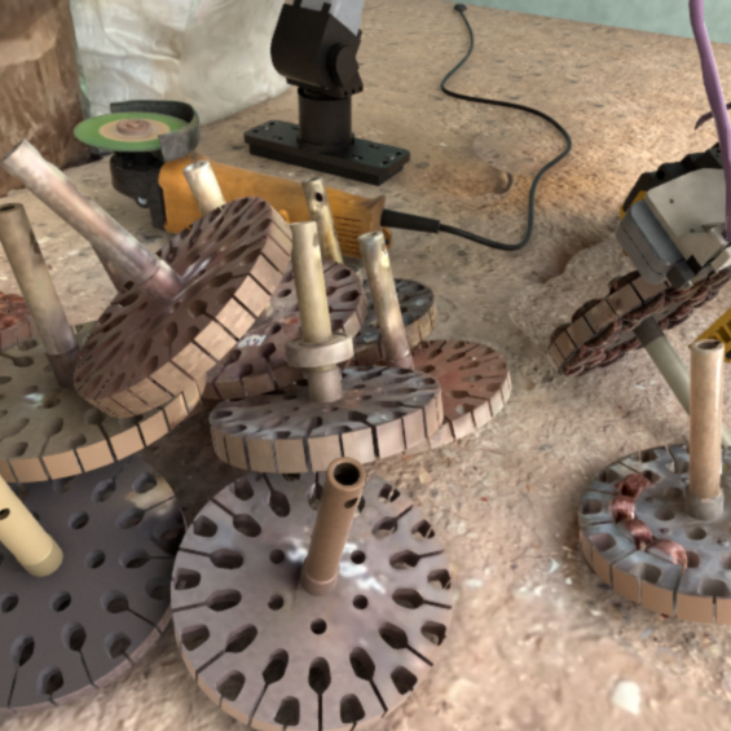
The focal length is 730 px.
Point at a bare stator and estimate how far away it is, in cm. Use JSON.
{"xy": [318, 554], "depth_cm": 32.3}
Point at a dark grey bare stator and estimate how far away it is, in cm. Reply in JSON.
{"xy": [30, 569], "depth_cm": 34.7}
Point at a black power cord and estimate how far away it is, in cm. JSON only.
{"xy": [414, 225], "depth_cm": 66.7}
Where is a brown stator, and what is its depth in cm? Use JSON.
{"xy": [196, 273], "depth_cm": 37.5}
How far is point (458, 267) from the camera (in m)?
0.69
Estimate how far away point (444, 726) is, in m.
0.34
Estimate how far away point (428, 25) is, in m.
1.55
